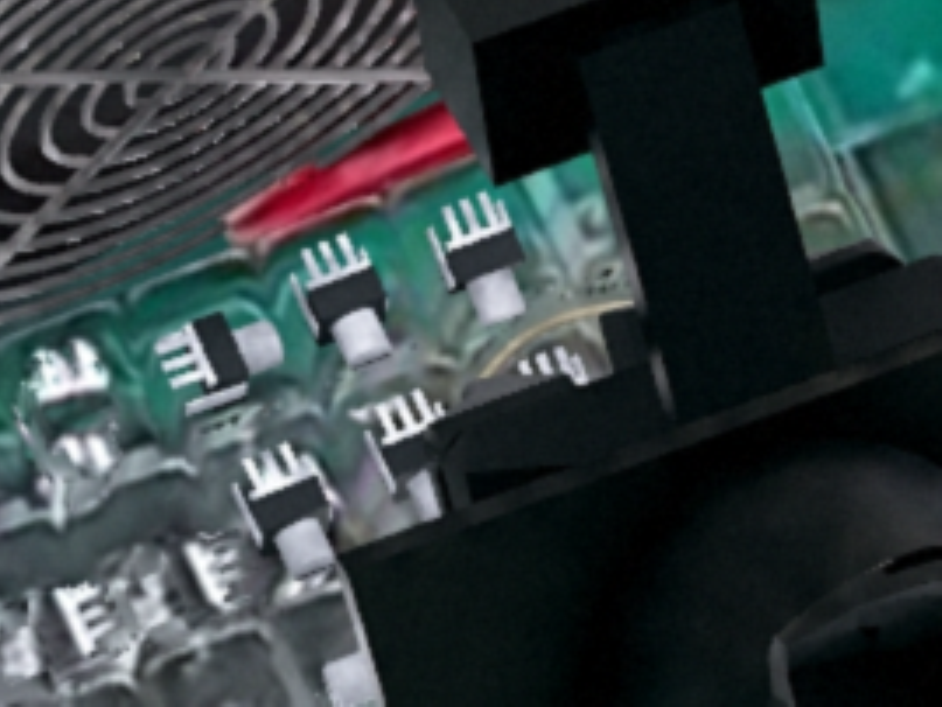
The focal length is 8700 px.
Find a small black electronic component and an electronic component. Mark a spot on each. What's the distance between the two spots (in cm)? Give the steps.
Small black electronic component: pixel (260, 351), depth: about 115.2 cm
Electronic component: pixel (187, 589), depth: about 113.5 cm
Difference in the image plane: about 3.2 cm
Depth difference = 115.2 - 113.5 = 1.7 cm
Distance = sqrt(difference in the image plane^2 + depth difference^2) = sqrt(3.2^2 + 1.7^2) = 3.6 cm
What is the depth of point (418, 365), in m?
1.15
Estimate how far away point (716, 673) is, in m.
1.00
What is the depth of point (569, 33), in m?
1.00
